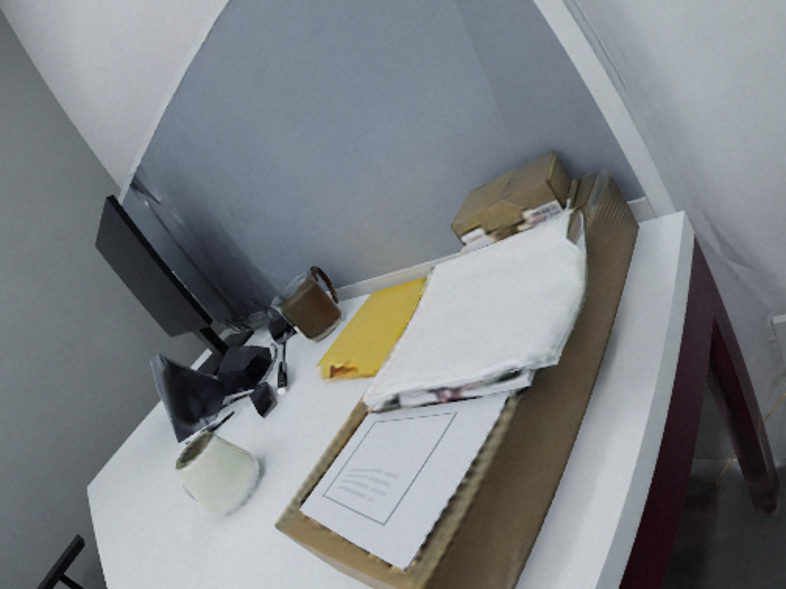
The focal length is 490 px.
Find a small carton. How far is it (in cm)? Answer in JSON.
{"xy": [506, 195], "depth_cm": 51.3}
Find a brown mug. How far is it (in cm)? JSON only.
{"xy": [300, 298], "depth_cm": 86.1}
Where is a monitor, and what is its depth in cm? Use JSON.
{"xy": [159, 304], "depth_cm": 122.1}
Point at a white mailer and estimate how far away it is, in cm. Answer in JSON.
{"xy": [498, 304], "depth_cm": 39.8}
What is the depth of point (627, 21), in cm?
46.3
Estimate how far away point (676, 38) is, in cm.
44.7
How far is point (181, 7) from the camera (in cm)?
77.1
